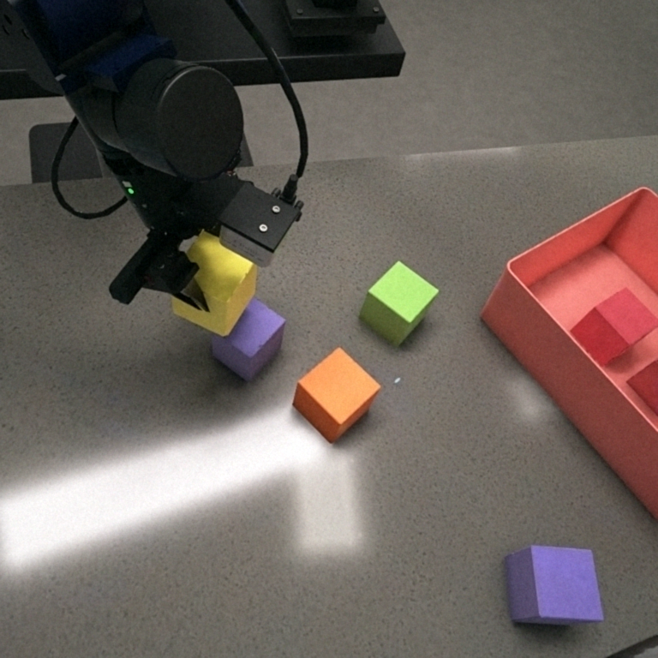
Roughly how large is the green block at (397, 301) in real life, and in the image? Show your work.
Actual size ≈ 7.7 cm
Opposite edges: (375, 330), (418, 276)
Size in the image = √((418 - 375)² + (330 - 276)²) = 69 px
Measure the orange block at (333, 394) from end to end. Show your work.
Actual size ≈ 7.8 cm
Opposite edges: (307, 421), (361, 367)
Size in the image = √((361 - 307)² + (421 - 367)²) = 76 px
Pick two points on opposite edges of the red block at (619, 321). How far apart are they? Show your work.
Actual size ≈ 7.8 cm
Opposite edges: (586, 348), (642, 303)
Size in the image = √((642 - 586)² + (348 - 303)²) = 72 px
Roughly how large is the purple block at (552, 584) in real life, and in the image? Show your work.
Actual size ≈ 7.7 cm
Opposite edges: (508, 589), (597, 580)
Size in the image = √((597 - 508)² + (589 - 580)²) = 89 px
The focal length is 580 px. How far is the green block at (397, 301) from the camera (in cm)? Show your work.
Depth = focal length × actual size / size in the image = 580 × 7.7 / 69 = 64.7 cm
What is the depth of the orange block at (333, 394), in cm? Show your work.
Depth = focal length × actual size / size in the image = 580 × 7.8 / 76 = 59.5 cm
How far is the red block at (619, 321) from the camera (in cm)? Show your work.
Depth = focal length × actual size / size in the image = 580 × 7.8 / 72 = 62.8 cm
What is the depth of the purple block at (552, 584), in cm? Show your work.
Depth = focal length × actual size / size in the image = 580 × 7.7 / 89 = 50.2 cm
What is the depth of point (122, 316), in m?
0.614
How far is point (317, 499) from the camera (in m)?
0.550
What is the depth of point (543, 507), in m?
0.581
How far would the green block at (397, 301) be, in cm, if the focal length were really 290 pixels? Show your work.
Depth = focal length × actual size / size in the image = 290 × 7.7 / 69 = 32.4 cm
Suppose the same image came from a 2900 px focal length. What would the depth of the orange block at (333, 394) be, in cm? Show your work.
Depth = focal length × actual size / size in the image = 2900 × 7.8 / 76 = 297.6 cm
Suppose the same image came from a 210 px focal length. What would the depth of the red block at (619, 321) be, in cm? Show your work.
Depth = focal length × actual size / size in the image = 210 × 7.8 / 72 = 22.8 cm
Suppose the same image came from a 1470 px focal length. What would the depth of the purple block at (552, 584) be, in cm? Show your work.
Depth = focal length × actual size / size in the image = 1470 × 7.7 / 89 = 127.2 cm
